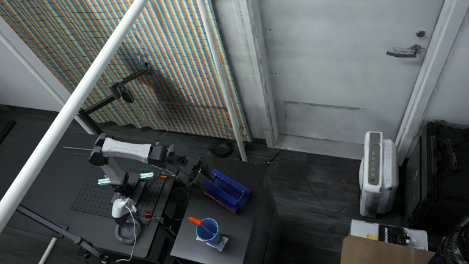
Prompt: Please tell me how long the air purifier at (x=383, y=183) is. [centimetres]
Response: 55 centimetres

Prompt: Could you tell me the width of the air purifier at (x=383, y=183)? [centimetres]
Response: 25 centimetres

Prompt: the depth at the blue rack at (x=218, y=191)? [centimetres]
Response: 153 centimetres

